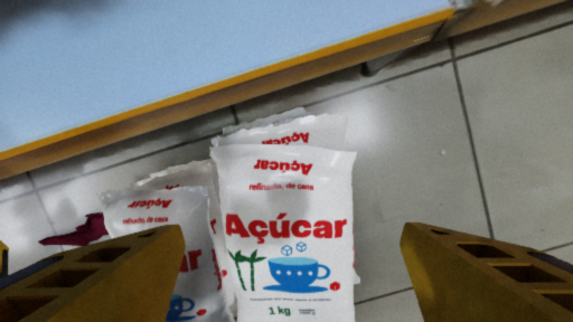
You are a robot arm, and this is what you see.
In the plane normal to the approach direction, the tool must move to align with the white sugar bag at (311, 271) by 2.4 centimeters right and 14.4 centimeters down.
Taken left-right from the claw, the spot at pixel (316, 130) is located 3.1 centimeters right.
To line up with the spot at pixel (188, 265), the gripper must shift left.
The off-center distance of the spot at pixel (246, 258) from the gripper centerline is 4.5 centimeters left.
From the viewpoint of this photo, the white sugar bag at (311, 271) is 23.9 centimeters away.
